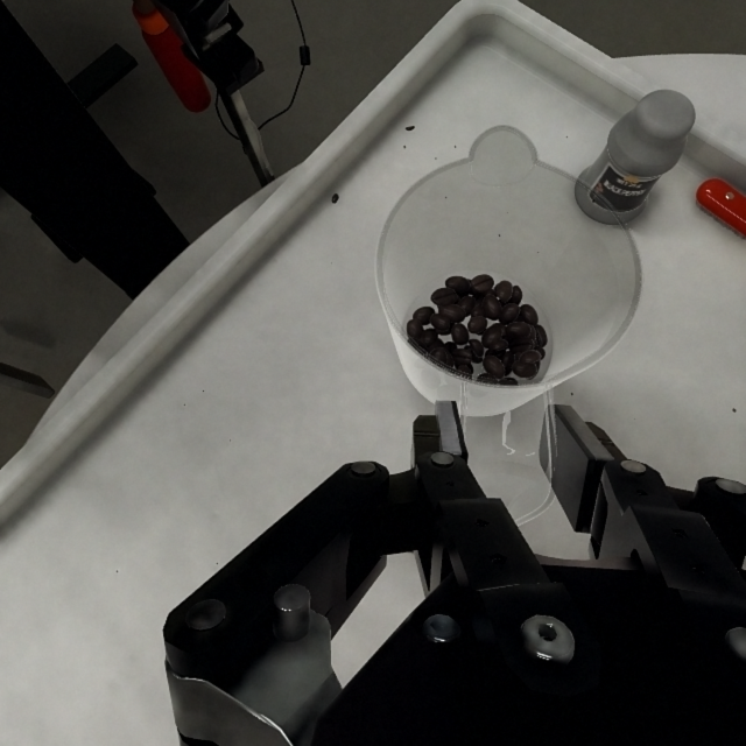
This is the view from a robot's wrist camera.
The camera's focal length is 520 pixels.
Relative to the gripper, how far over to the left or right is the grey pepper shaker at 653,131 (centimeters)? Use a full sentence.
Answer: The TCP must translate sideways to align with the grey pepper shaker at 653,131, by 9.0 cm right.
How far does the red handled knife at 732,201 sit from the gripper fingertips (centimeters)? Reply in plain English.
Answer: Straight-line range from the fingertips to the red handled knife at 732,201: 25.2 cm.
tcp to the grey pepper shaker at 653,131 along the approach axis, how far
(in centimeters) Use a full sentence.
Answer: The approach-axis offset between the TCP and the grey pepper shaker at 653,131 is 13.3 cm.
